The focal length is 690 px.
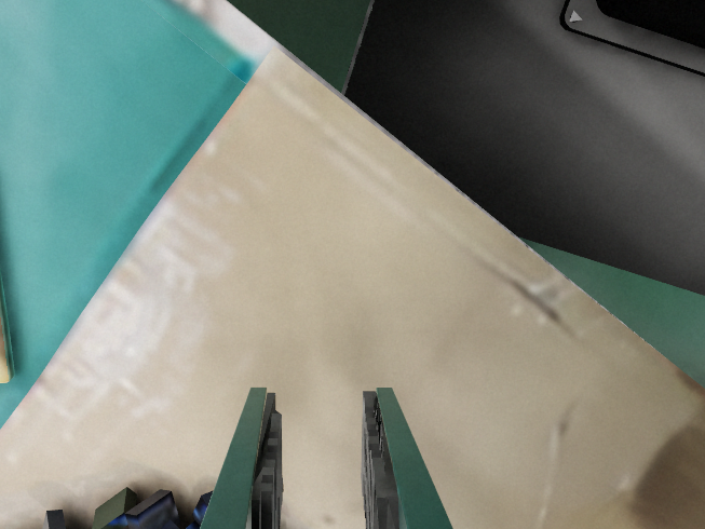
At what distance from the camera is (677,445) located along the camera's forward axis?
206 mm

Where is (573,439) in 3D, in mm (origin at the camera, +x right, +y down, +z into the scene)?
(63, 50, 204)

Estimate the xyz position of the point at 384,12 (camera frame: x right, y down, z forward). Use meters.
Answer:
(0.026, -0.202, 0.555)

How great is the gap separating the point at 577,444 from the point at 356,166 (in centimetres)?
10.2

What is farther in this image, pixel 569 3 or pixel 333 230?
pixel 569 3

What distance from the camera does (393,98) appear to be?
0.569 m

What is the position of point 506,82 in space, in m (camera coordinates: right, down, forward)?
(0.125, -0.149, 0.572)

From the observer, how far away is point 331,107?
0.180m

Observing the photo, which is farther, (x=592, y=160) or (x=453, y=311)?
(x=592, y=160)

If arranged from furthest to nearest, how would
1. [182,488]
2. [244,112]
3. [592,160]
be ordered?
[592,160]
[182,488]
[244,112]

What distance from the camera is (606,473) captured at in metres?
0.206

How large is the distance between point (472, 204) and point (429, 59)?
0.406 meters

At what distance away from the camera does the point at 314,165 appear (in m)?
0.183

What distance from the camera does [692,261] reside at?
61.3 cm

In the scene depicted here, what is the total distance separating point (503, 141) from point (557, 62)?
0.249 feet

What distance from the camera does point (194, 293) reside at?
0.188 metres

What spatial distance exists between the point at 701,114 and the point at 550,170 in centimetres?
13.0

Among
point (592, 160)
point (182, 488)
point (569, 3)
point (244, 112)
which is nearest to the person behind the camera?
point (244, 112)

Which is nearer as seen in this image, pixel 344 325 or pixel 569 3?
pixel 344 325

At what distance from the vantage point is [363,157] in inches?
7.22

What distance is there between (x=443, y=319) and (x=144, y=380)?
0.085 metres

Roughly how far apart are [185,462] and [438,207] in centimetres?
10.2

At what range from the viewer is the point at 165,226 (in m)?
0.184
